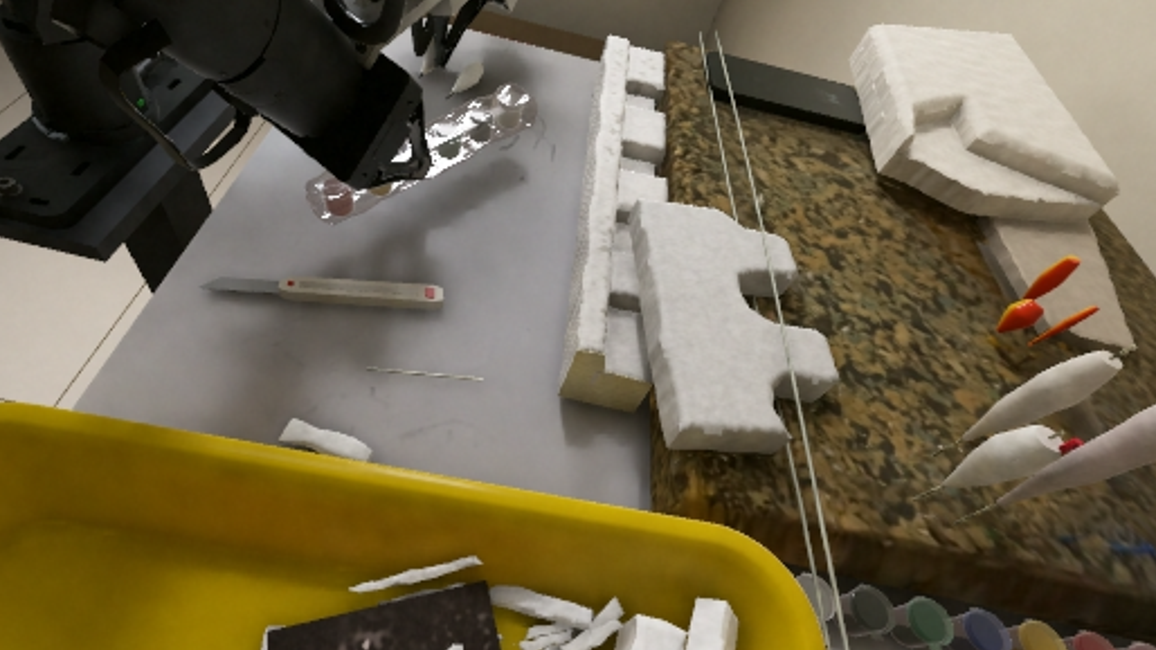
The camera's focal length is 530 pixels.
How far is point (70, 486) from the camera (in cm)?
23.3
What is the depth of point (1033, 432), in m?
0.217
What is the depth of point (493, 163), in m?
0.454
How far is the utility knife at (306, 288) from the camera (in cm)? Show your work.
Real size ≈ 14.3 cm
Endpoints: (209, 283), (442, 297)
Apparent size = √((442 - 209)² + (297 - 283)²) = 233 px
Distance from the camera = focal length · real size / apparent size = 530 · 14.3 / 233 = 32.5 cm
